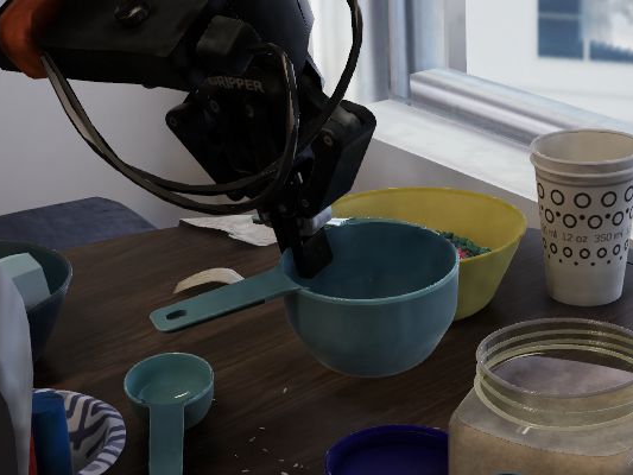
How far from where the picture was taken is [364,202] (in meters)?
1.245

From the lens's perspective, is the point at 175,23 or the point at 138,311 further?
the point at 138,311

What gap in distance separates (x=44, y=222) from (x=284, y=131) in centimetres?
163.3

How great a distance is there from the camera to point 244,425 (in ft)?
3.315

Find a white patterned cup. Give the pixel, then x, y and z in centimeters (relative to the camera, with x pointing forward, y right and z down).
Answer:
(580,253), at (115.0, 20.4, 1.2)

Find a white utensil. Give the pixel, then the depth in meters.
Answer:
(206, 276), 1.227 meters

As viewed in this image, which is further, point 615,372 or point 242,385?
point 242,385

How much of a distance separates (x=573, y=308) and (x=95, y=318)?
0.379 meters

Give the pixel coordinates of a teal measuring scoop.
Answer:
(184, 384)

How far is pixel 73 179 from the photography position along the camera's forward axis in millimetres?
2600

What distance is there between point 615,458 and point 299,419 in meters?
0.345

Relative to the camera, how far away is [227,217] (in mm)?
1367

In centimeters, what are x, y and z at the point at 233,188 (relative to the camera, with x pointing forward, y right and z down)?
(61.1, -3.4, -2.0)

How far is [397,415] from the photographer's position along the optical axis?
39.97 inches

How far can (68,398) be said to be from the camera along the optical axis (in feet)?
3.213

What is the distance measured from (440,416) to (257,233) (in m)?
0.384

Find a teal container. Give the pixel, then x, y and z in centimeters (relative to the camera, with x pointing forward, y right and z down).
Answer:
[385, 292], at (79.1, 3.7, 2.9)

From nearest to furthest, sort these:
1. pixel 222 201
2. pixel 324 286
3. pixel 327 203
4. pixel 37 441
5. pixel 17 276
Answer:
1. pixel 327 203
2. pixel 324 286
3. pixel 37 441
4. pixel 17 276
5. pixel 222 201

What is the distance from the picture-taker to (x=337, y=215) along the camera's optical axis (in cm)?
122.8

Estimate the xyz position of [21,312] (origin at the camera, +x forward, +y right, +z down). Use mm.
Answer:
(165, -33, 8)

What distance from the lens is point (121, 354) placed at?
1.125 m
